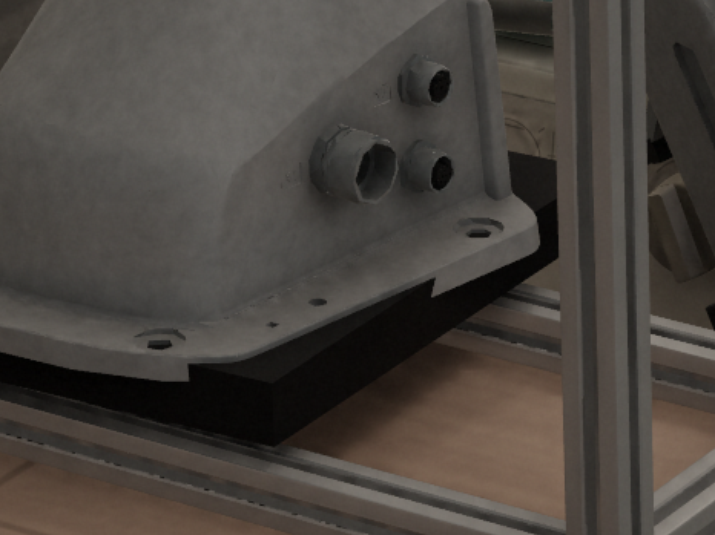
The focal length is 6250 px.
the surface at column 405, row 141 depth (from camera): 2.03 m
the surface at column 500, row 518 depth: 1.92 m
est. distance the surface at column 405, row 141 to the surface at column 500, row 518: 0.16 m
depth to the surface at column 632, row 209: 1.84 m
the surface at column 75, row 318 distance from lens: 1.98 m
